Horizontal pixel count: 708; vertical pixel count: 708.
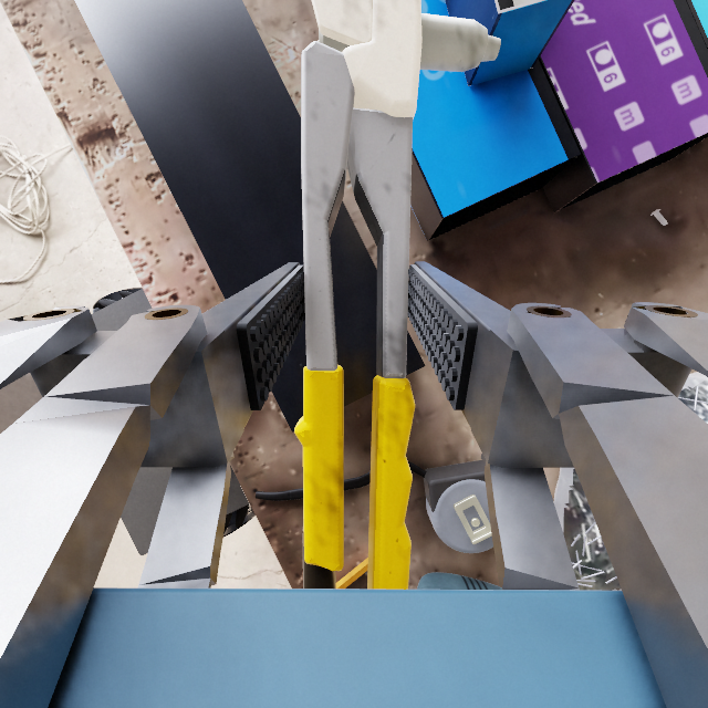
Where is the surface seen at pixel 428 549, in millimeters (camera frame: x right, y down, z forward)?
(58, 153, 243)

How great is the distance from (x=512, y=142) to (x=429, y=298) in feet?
0.588

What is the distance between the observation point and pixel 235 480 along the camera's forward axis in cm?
71.6

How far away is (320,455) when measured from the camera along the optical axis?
0.380 feet

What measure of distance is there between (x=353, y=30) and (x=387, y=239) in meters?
0.079

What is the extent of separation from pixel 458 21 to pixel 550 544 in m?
0.180

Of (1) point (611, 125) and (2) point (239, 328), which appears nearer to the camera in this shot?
(2) point (239, 328)

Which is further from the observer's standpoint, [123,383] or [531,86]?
[531,86]

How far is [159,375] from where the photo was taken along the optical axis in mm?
31

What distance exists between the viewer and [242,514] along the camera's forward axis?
2.848 feet

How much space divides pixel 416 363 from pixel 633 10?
10.13 inches

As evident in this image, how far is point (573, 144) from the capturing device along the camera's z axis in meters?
0.196

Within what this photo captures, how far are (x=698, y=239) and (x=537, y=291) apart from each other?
0.128 meters

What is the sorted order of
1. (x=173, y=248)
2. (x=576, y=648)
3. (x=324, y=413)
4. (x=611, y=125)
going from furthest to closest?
(x=173, y=248) → (x=611, y=125) → (x=324, y=413) → (x=576, y=648)

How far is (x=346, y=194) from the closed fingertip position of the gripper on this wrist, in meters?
0.147

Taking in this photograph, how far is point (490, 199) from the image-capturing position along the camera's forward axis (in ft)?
0.777

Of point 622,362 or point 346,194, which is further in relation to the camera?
point 346,194

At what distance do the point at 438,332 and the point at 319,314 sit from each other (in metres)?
0.053

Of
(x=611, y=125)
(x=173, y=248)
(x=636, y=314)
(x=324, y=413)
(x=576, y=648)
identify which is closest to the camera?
(x=576, y=648)

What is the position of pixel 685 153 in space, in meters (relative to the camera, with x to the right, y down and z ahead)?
(0.251, -0.152, 0.236)

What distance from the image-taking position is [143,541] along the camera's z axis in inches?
28.38

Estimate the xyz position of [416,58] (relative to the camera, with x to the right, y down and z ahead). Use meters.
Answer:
(0.024, -0.113, 0.119)

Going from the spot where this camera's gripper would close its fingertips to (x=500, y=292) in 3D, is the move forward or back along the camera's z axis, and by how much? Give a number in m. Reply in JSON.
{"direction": "forward", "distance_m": 0.110}

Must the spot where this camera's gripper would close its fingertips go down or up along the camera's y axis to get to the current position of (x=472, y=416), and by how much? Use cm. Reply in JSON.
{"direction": "down", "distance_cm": 3.9}

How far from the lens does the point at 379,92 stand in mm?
118

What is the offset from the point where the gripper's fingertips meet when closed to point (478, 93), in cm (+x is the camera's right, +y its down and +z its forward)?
(7.7, -13.7, 6.6)

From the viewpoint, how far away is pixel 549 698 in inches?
0.53
